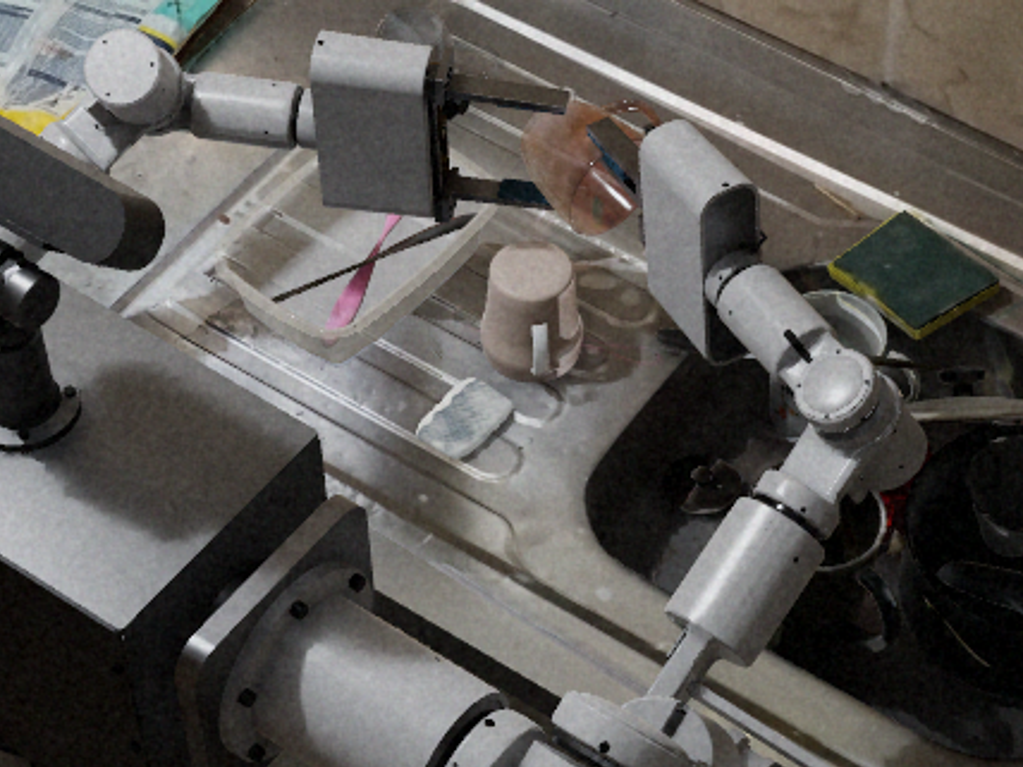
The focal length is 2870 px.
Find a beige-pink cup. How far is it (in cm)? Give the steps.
Position in the image: (546, 314)
Endpoints: (530, 241), (530, 381)
Span in the image = 381 - 241 = 140 px
Actual span: about 11.3 cm
Depth = focal length * actual span / span in the image = 2870 * 11.3 / 140 = 231.7 cm
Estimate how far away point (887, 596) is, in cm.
212.1
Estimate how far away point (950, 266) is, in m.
2.350
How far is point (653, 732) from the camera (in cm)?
157.7
